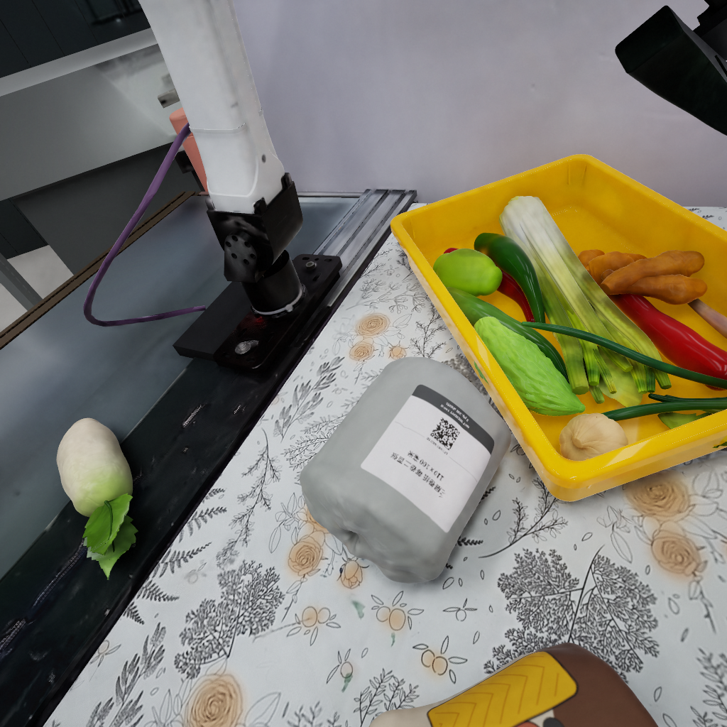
Tell me: the gray paper roll at (400,513) or the white radish at (107,482), which is nearer the camera?
(A) the white radish
(B) the gray paper roll
B
For this image, is the spring onion at (636,355) less than 0.1 m away from the camera?
(A) Yes
(B) No
B
Tell me: the orange vegetable at (649,277) or the spot at (621,543), which is nearer the camera?
(A) the spot at (621,543)
(B) the orange vegetable at (649,277)
A
How far apart, point to point, are the spring onion at (636,355) and the orange vegetable at (649,277)?
(A) 0.111 m
(B) 0.063 m
A
Which one is less deep in the scene, the curved green chilli at (525,277) or the spot at (149,220)?
(A) the curved green chilli at (525,277)
(B) the spot at (149,220)
A
